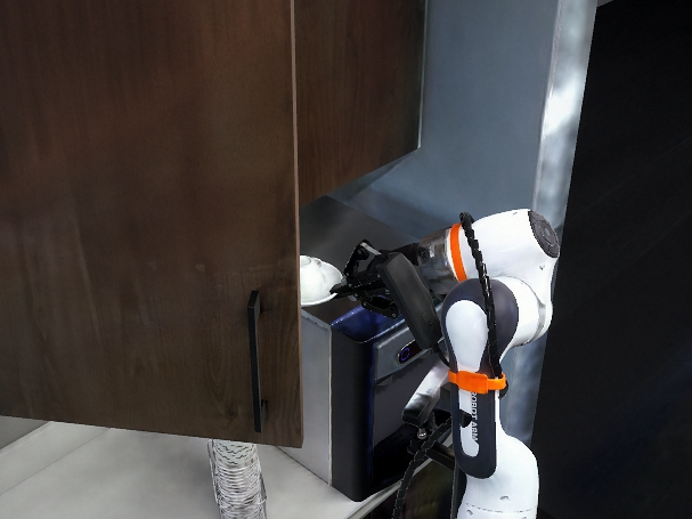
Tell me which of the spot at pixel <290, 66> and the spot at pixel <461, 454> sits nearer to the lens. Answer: the spot at pixel <290, 66>
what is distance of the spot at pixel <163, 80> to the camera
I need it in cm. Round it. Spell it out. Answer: one hundred six centimetres
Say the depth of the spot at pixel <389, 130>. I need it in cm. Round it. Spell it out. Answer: two hundred four centimetres
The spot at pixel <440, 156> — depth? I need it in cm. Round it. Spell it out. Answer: two hundred fourteen centimetres
